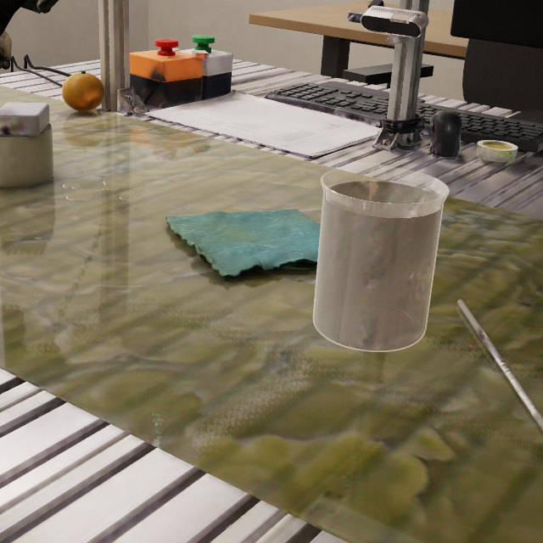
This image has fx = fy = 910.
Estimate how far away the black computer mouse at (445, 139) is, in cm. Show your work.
Real size: about 6.1 cm
Endpoints: (445, 157), (446, 111)
Size in pixels = sqrt((446 - 445)^2 + (157 - 111)^2) = 46 px
Depth = focal length * real size / size in pixels = 910 * 6.1 / 46 = 120.7 cm
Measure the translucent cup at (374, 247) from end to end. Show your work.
Real size: about 15.0 cm
Endpoints: (357, 350), (388, 166)
Size in pixels = sqrt((388 - 357)^2 + (350 - 166)^2) = 187 px
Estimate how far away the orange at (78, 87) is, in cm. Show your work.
Real size: about 5.8 cm
Endpoints: (68, 77), (98, 106)
Size in pixels = sqrt((98 - 68)^2 + (106 - 77)^2) = 42 px
Depth = focal length * real size / size in pixels = 910 * 5.8 / 42 = 125.7 cm
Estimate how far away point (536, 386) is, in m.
0.651
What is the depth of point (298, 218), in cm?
93.4
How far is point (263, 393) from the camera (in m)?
0.620
